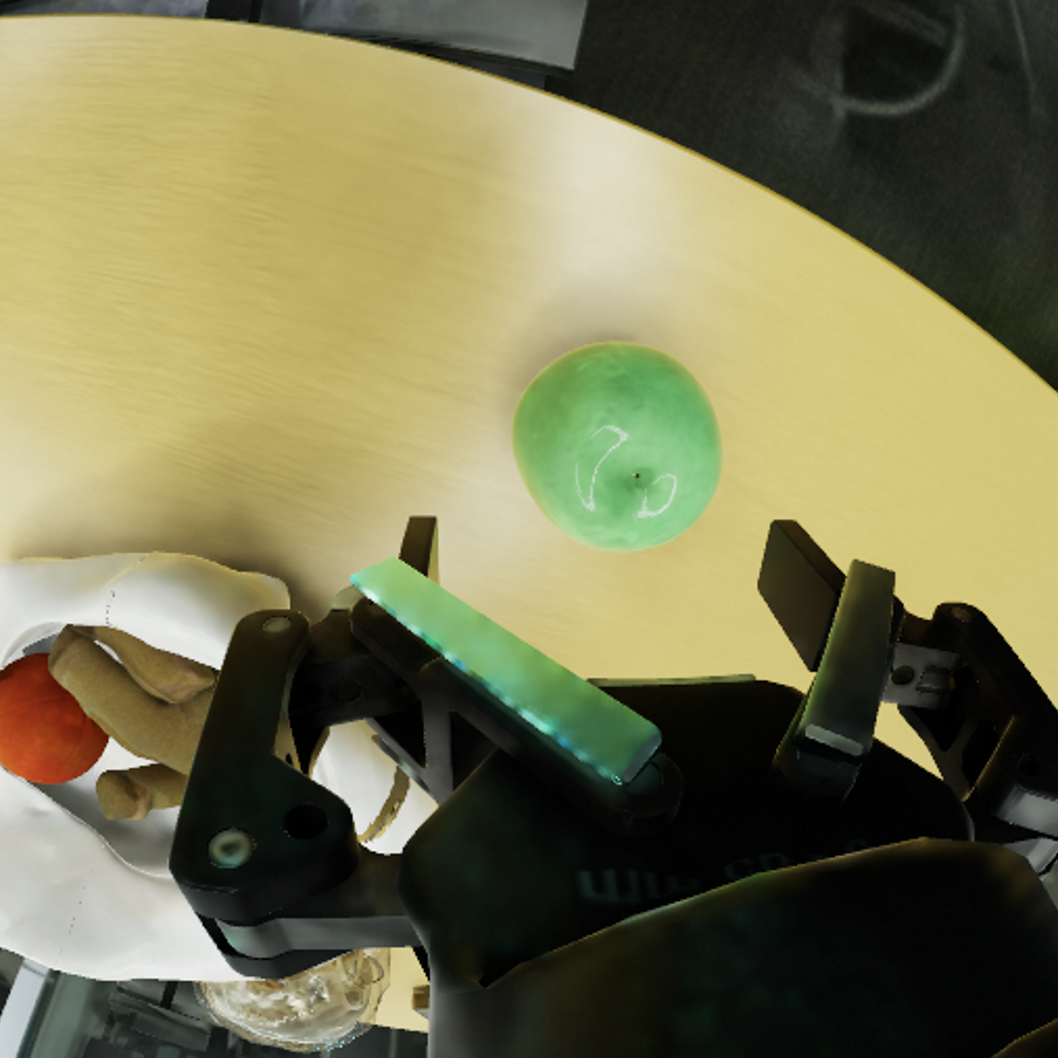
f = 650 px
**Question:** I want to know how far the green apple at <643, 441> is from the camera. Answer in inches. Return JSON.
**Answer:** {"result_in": 8.1}

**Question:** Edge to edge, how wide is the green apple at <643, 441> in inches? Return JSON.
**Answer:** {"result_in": 3.0}

